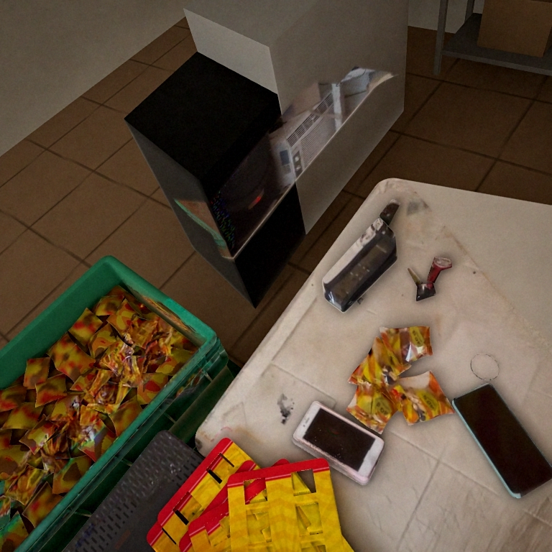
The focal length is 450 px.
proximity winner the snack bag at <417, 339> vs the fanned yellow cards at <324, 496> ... the fanned yellow cards
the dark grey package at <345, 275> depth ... 88.7cm
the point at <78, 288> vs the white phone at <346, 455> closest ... the white phone at <346, 455>
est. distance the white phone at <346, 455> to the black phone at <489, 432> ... 22.4cm
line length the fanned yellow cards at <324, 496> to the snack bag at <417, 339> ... 30.4cm
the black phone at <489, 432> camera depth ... 70.4cm
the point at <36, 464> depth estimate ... 91.8cm
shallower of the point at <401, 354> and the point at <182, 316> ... the point at <401, 354>
